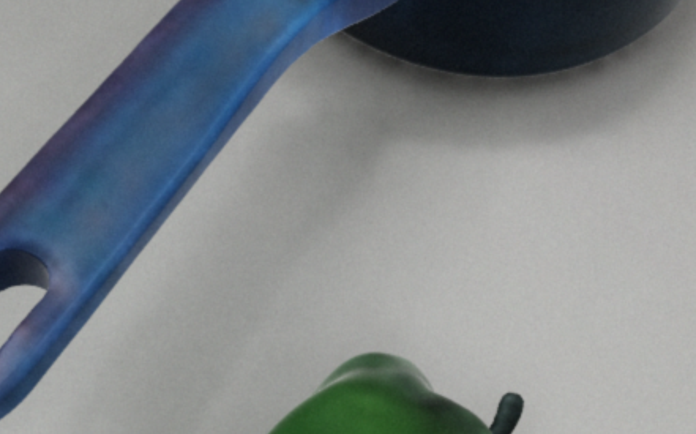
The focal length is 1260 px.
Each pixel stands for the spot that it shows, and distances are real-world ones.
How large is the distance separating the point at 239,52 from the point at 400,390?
0.08 metres

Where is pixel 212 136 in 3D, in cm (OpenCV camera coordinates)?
(-2.9, -1.7, 27.5)

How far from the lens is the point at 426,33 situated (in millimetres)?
381

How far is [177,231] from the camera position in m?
0.37

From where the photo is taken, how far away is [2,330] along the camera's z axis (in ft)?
1.17

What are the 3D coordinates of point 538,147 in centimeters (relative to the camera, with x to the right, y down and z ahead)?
(6.0, -2.2, 39.2)

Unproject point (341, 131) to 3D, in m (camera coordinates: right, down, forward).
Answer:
(-0.002, -0.026, 0.393)

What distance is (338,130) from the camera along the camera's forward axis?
0.39 meters

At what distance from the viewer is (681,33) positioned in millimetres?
417

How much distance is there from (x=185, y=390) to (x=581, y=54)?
0.16m

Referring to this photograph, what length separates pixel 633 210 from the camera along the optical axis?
0.38 m

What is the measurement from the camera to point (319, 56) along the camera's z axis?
0.41 m

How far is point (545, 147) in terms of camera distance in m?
0.39

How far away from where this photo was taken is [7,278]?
0.26m
